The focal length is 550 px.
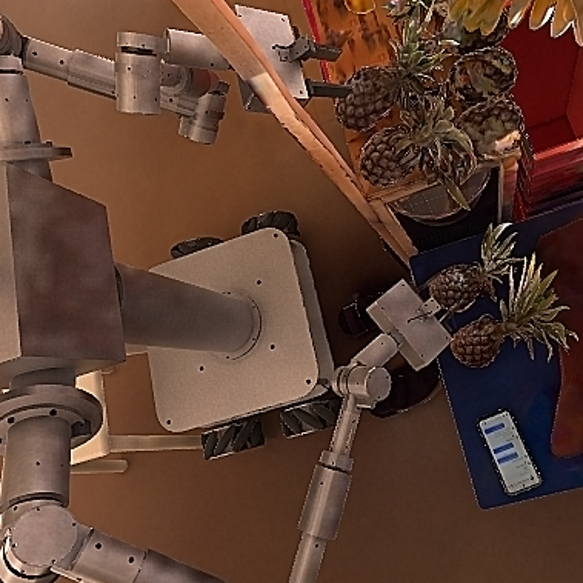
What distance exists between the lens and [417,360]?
990mm

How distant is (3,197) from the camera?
2.786ft

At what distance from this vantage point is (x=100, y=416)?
0.89 m

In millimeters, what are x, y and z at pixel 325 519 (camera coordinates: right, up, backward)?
(54, -332, -828)

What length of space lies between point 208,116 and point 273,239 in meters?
0.56

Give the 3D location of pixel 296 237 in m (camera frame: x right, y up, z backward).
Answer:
(0.020, 0.175, -1.766)

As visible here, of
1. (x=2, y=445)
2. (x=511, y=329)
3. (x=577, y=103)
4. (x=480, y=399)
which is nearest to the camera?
(x=2, y=445)

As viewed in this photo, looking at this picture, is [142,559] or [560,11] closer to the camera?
[142,559]

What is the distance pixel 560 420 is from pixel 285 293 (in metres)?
0.77

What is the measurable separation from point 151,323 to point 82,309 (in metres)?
0.23

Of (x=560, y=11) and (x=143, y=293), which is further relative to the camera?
(x=143, y=293)

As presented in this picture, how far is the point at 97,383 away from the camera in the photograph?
4.955ft

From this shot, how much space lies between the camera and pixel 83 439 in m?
0.93

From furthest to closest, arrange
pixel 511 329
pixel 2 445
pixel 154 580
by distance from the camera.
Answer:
pixel 511 329
pixel 2 445
pixel 154 580

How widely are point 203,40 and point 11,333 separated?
470 millimetres

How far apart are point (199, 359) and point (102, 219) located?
0.66 m

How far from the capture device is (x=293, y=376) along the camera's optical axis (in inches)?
58.67

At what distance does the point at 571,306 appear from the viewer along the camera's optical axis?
1138mm

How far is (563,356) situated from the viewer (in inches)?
44.62

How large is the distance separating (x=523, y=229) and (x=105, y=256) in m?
0.90

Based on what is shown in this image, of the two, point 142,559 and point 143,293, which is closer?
point 142,559

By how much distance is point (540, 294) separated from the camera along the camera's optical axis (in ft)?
3.44

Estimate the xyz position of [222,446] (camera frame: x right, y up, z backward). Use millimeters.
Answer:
(-189, -441, -1646)
